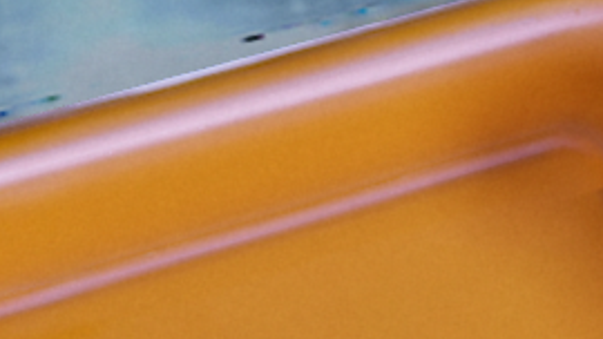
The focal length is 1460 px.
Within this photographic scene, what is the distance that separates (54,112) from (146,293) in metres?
0.035

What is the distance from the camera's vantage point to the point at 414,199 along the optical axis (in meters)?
0.259

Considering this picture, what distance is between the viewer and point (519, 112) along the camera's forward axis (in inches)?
10.26

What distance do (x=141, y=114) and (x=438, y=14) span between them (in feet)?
0.178

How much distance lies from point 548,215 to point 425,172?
2.3 cm

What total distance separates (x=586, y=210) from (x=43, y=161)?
9.6cm

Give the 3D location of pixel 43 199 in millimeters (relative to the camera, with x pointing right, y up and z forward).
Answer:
(-42, -5, 239)

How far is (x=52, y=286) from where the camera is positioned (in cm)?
24.7

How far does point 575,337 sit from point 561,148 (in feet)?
0.114

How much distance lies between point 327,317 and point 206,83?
45mm

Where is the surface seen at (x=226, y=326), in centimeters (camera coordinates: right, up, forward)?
(-1.3, -2.7, 24.8)

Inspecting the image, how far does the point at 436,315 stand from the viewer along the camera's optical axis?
25.2 cm

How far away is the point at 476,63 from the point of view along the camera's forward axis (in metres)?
0.252

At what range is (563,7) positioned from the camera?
254 millimetres

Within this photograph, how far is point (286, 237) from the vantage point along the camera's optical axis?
25.4 cm

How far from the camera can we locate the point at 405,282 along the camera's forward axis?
0.831 feet

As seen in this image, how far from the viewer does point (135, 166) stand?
0.790ft

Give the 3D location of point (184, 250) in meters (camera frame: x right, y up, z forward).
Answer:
(-0.020, -0.014, 0.252)
